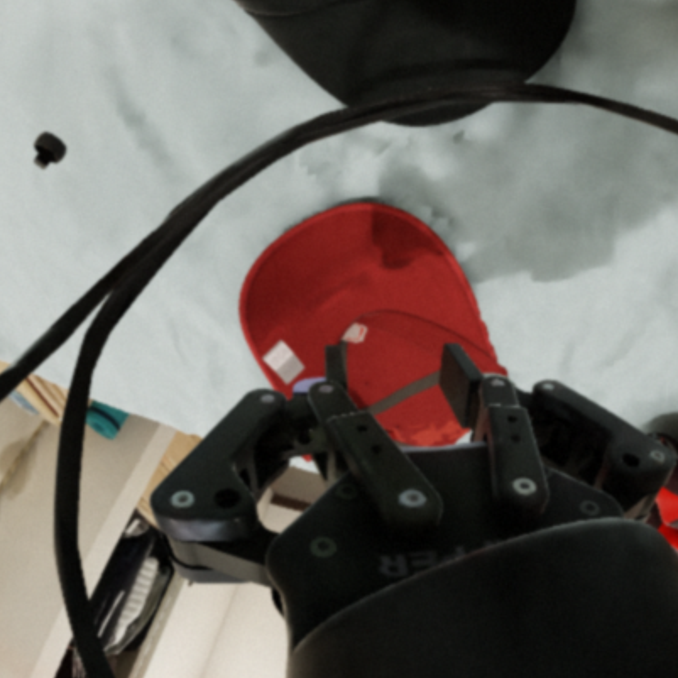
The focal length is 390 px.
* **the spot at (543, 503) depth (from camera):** 70 millimeters.
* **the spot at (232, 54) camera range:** 181 millimeters.
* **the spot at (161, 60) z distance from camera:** 174 millimeters.
